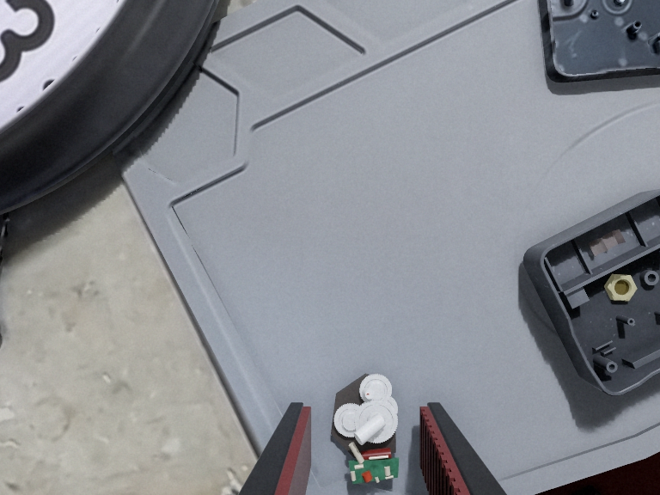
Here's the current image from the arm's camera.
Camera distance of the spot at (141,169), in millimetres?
153 mm
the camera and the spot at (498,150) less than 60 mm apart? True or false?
false
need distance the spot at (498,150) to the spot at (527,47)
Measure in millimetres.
41 mm
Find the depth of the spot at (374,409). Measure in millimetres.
142 mm
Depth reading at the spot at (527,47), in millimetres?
146 mm
